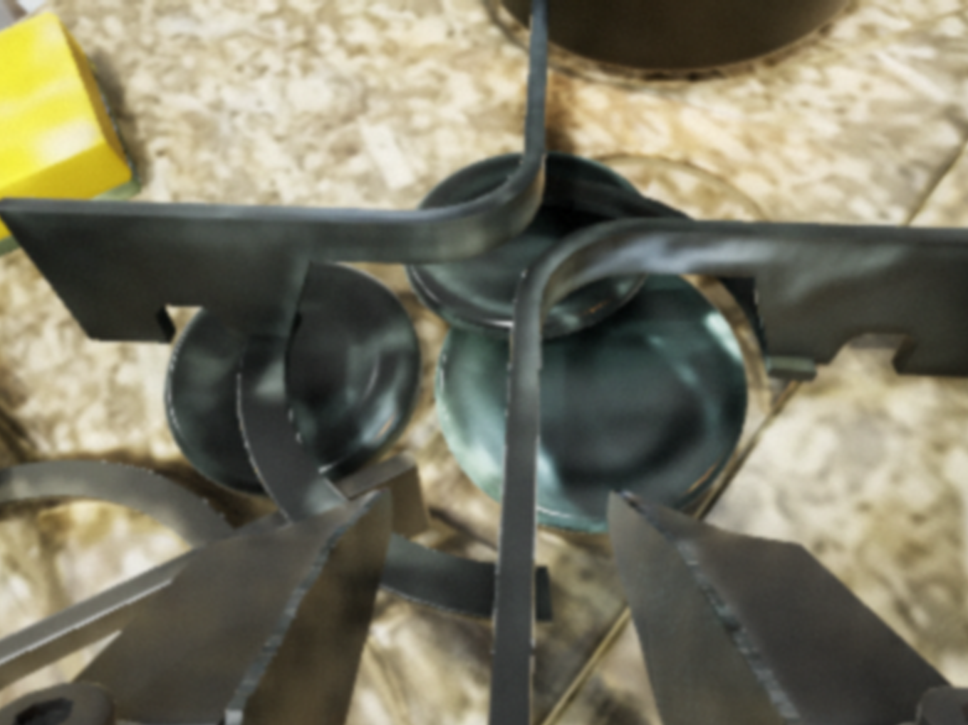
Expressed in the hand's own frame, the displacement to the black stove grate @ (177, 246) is 70 mm to the left, 41 mm up and 51 mm forward.
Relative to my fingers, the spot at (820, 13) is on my right.
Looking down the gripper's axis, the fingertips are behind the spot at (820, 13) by 148 mm.
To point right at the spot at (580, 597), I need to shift 22 mm to the right and 48 mm down.
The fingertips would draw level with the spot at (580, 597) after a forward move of 59 mm.
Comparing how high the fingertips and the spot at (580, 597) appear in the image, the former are higher.
